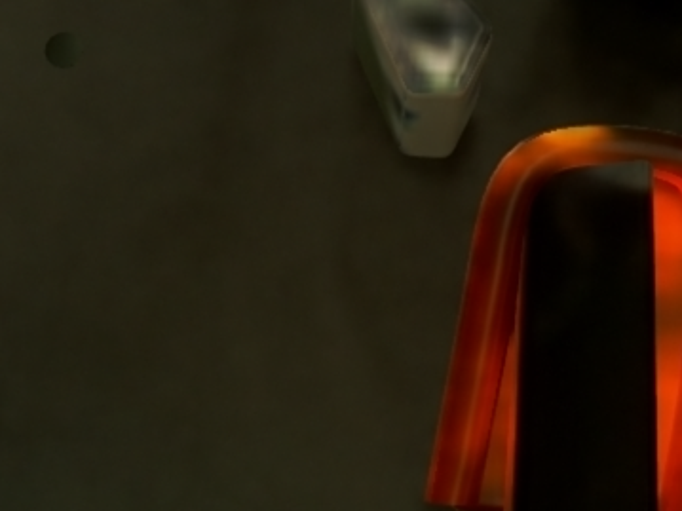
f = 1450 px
(1) please estimate depth for pixel (548, 282)
Use cm. Leave out the unit.
Solution: 15.0
(2) At what distance from the camera does pixel (603, 232) appear? Use cm. Leave out the unit.
Solution: 15.2
(3) Compared with pixel (565, 198), is pixel (12, 147) farther from the camera? Reply YES or NO.
Solution: YES.
(4) Given pixel (565, 483) and pixel (293, 234), return the one closer to the camera.
Solution: pixel (565, 483)
